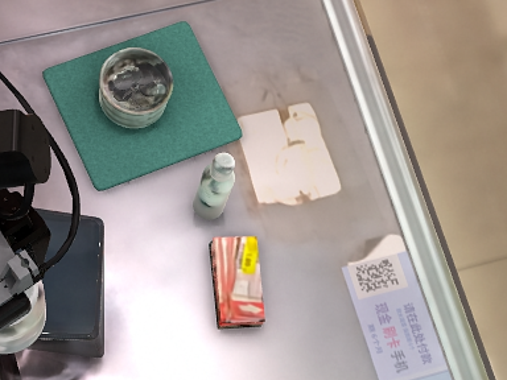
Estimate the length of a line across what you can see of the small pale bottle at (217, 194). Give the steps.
Actual span ≈ 3.5 cm
Opposite edges: (198, 188), (228, 198)
Span in the image = sqrt((228 - 198)^2 + (198 - 188)^2) = 32 px
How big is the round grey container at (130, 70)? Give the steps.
Actual span ≈ 9.0 cm
Opposite edges: (135, 47), (135, 127)
Span in the image = 127 - 47 = 80 px
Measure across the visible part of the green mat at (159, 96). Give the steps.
Actual span ≈ 18.3 cm
Opposite edges: (68, 131), (215, 76)
Span in the image = sqrt((215 - 68)^2 + (131 - 76)^2) = 157 px
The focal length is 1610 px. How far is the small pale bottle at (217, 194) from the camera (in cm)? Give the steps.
Distance from the camera = focal length * actual span / span in the image = 1610 * 3.5 / 32 = 176.1 cm
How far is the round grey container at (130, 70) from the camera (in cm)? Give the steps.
Distance from the camera = focal length * actual span / span in the image = 1610 * 9.0 / 80 = 181.1 cm
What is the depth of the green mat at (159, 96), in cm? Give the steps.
Distance from the camera = focal length * actual span / span in the image = 1610 * 18.3 / 157 = 187.7 cm
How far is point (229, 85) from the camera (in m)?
1.86
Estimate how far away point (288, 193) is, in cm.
183.2
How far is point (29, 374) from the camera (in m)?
1.71
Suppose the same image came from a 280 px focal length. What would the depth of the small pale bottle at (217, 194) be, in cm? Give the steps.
Distance from the camera = focal length * actual span / span in the image = 280 * 3.5 / 32 = 30.6 cm
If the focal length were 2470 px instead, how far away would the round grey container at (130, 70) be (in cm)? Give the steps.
Distance from the camera = focal length * actual span / span in the image = 2470 * 9.0 / 80 = 277.9 cm
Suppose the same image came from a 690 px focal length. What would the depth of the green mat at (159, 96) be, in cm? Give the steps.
Distance from the camera = focal length * actual span / span in the image = 690 * 18.3 / 157 = 80.4 cm
